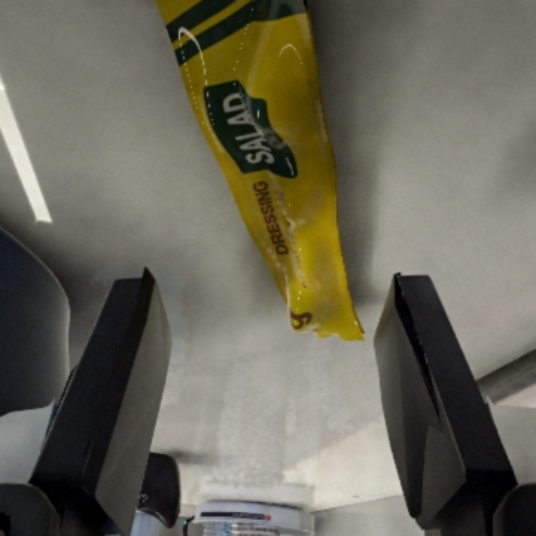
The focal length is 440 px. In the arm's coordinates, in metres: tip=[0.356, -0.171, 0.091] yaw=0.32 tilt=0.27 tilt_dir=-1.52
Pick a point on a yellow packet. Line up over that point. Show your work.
Yellow packet: at (255, 118)
Going straight down, the gripper lands at: (281, 217)
Error right in the picture ≈ -0.004 m
Error up in the picture ≈ 0.032 m
Picture right, in the arm's axes = (cos(yaw), sin(yaw)) = (cos(0.32), sin(0.32)) = (0.949, 0.315)
Picture up, in the arm's axes = (-sin(yaw), cos(yaw)) = (-0.315, 0.949)
Move = error right × picture right + error up × picture up = -0.004 × (0.949, 0.315) + 0.032 × (-0.315, 0.949) = (-0.014, 0.029) m
Target = tip + move = (0.356, -0.171) + (-0.014, 0.029) = (0.342, -0.142) m
Distance to move = √((-0.014)² + 0.029²) = 0.032 m
Lined up to begin with (within 0.02 m)? 0.032 ≥ 0.02, so no
